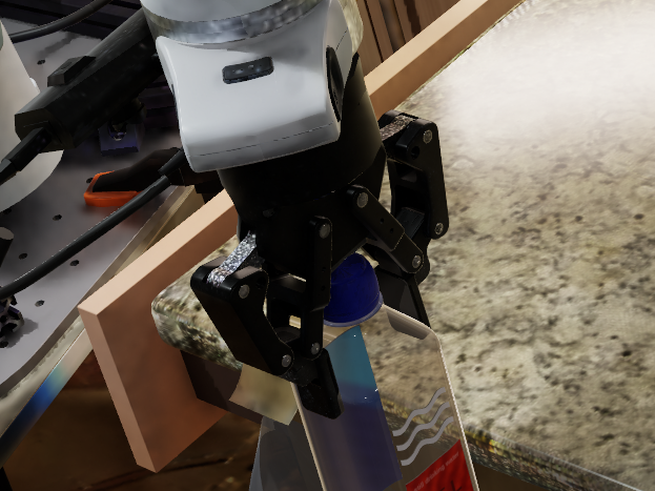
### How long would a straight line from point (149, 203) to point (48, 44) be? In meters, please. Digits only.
0.24

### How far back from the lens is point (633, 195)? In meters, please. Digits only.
1.48

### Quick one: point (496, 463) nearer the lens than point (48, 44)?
yep

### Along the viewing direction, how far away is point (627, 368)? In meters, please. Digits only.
1.36

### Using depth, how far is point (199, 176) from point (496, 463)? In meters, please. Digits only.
0.42

